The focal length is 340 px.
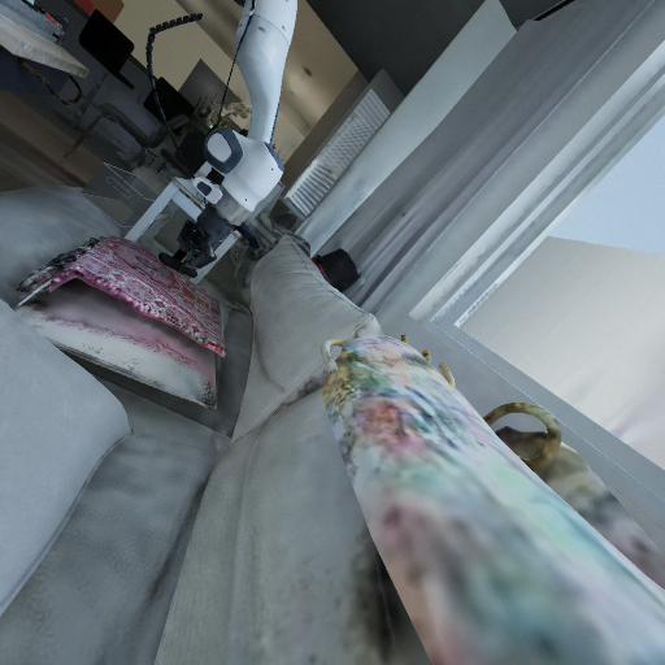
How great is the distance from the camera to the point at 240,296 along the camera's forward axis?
166.8 cm

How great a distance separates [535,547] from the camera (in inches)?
8.80

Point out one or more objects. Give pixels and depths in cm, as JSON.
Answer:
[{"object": "colorful floral fabric", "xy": [492, 511], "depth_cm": 24.5}, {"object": "red patterned pillow", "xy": [112, 270], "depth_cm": 62.5}, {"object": "clear plastic container", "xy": [108, 182], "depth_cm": 107.2}]

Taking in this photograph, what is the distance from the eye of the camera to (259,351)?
2.740 feet

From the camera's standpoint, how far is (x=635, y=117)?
933 mm

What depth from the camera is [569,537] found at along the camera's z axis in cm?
24.6

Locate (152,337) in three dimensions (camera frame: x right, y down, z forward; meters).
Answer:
(-0.357, 0.009, 0.677)

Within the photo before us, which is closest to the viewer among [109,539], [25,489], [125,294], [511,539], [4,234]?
[511,539]

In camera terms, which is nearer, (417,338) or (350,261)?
(417,338)

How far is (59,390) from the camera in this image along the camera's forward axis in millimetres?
419

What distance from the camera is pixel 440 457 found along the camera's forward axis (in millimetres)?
287

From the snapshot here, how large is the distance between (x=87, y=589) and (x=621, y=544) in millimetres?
574

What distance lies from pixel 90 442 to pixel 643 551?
0.62 meters

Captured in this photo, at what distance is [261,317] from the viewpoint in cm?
90.9

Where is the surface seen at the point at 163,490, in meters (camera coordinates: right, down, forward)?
(-0.278, 0.258, 0.558)

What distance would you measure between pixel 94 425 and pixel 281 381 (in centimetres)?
33.4

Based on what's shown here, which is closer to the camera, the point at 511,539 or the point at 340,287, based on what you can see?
the point at 511,539

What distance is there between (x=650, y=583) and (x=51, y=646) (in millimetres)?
524
